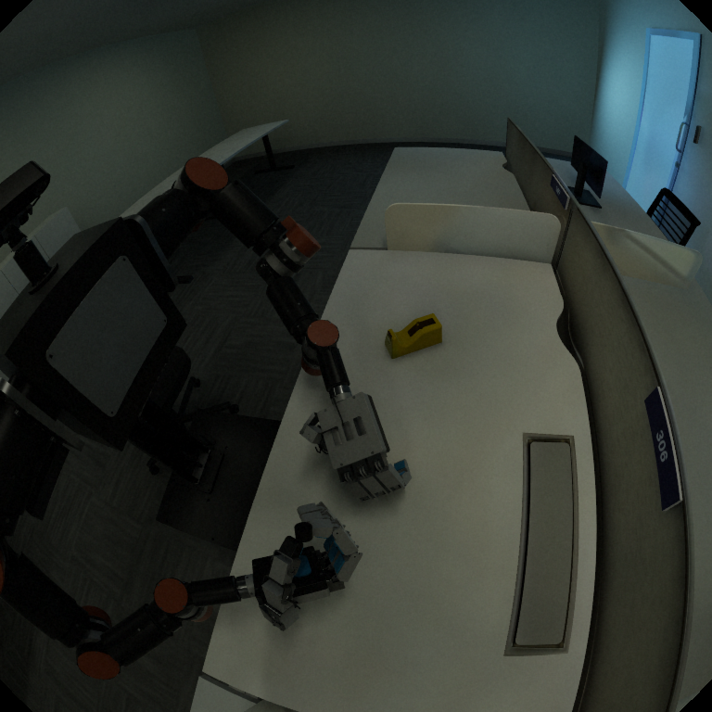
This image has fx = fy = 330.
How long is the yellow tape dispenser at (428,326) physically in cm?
Around 16.3 cm.
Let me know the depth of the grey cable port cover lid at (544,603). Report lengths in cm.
Around 44.5 cm.
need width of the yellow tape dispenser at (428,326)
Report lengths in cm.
Around 7.5 cm.
